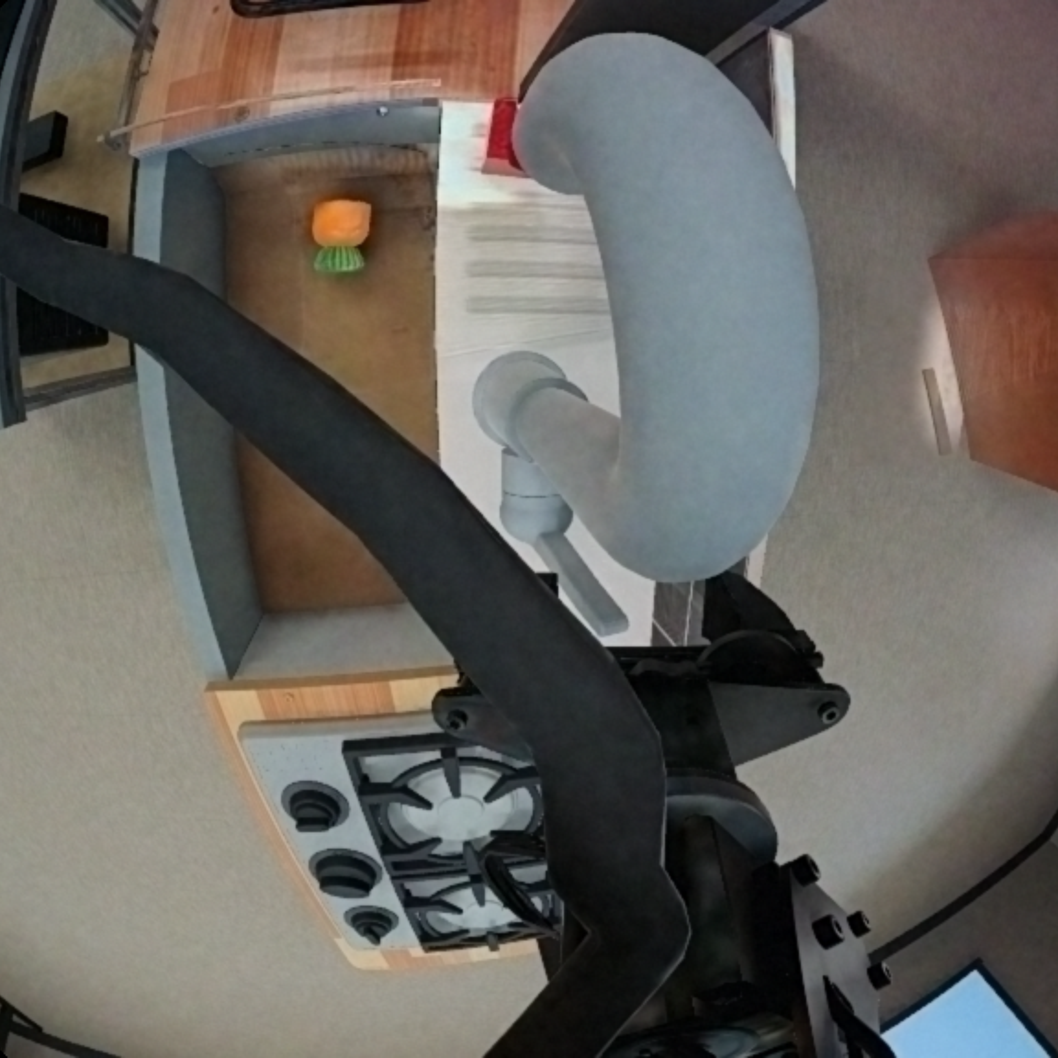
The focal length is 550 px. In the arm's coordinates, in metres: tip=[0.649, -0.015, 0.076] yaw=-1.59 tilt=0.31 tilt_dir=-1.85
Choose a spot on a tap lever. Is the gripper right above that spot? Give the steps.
Tap lever: pixel (542, 515)
Spot straight below the gripper: (557, 500)
Gap right in the picture ~ -0.019 m
Gap up in the picture ~ 0.014 m (measured parallel to the ground, though from here the point appears below the landing spot)
Picture right, in the arm's axes = (cos(yaw), sin(yaw)) = (cos(-1.59), sin(-1.59)) = (-0.019, -1.000)
Picture up, in the arm's axes = (-sin(yaw), cos(yaw)) = (1.000, -0.019)
Move = gap right * picture right + gap up * picture up = -0.019 * (-0.019, -1.000) + 0.014 * (1.000, -0.019) = (0.014, 0.019) m
Goal = tip + move = (0.649, -0.015) + (0.014, 0.019) = (0.663, 0.004) m
Distance to move = sqrt(0.014**2 + 0.019**2) = 0.024 m
Lined up (within 0.02 m)? 0.024 >= 0.02, so no
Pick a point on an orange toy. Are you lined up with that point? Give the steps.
Orange toy: pixel (331, 215)
Spot straight below the gripper: (557, 500)
Gap right in the picture ~ -0.122 m
Gap up in the picture ~ 0.170 m
Picture right, in the arm's axes = (cos(yaw), sin(yaw)) = (cos(-1.59), sin(-1.59)) = (-0.019, -1.000)
Picture up, in the arm's axes = (-sin(yaw), cos(yaw)) = (1.000, -0.019)
Move = gap right * picture right + gap up * picture up = -0.122 * (-0.019, -1.000) + 0.170 * (1.000, -0.019) = (0.172, 0.119) m
Goal = tip + move = (0.649, -0.015) + (0.172, 0.119) = (0.821, 0.104) m
Distance to move = sqrt(0.172**2 + 0.119**2) = 0.209 m
Lined up (within 0.02 m)? 0.209 >= 0.02, so no
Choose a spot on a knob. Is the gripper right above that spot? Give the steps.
Knob: pixel (357, 884)
Spot straight below the gripper: (557, 500)
Gap right in the picture ~ -0.171 m
Gap up in the picture ~ -0.264 m
Picture right, in the arm's axes = (cos(yaw), sin(yaw)) = (cos(-1.59), sin(-1.59)) = (-0.019, -1.000)
Picture up, in the arm's axes = (-sin(yaw), cos(yaw)) = (1.000, -0.019)
Move = gap right * picture right + gap up * picture up = -0.171 * (-0.019, -1.000) + (-0.264) * (1.000, -0.019) = (-0.261, 0.176) m
Goal = tip + move = (0.649, -0.015) + (-0.261, 0.176) = (0.388, 0.161) m
Distance to move = sqrt((-0.261)**2 + 0.176**2) = 0.315 m
Lined up (within 0.02 m)? 0.315 >= 0.02, so no
